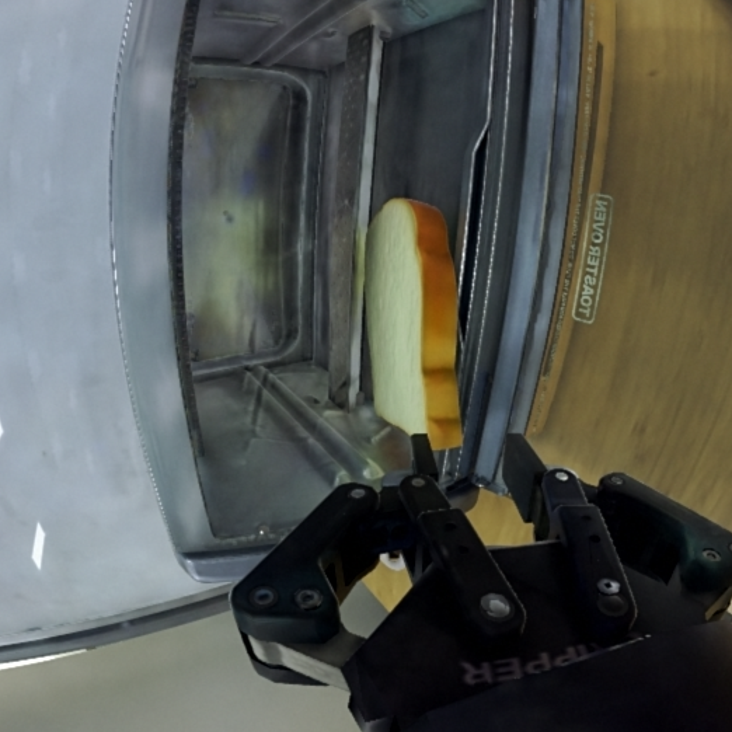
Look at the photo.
[request] What depth would a depth sensor at the camera report for the bread slice located at (415, 278), in mm?
[reply] 193 mm, roughly.
[request] Judging from the image, how far is point (72, 584) from the bread slice located at (415, 278), in mm?
[reply] About 579 mm.
[request] Would you say point (285, 474) sits under 500 mm away from the camera? True or false?
[reply] true
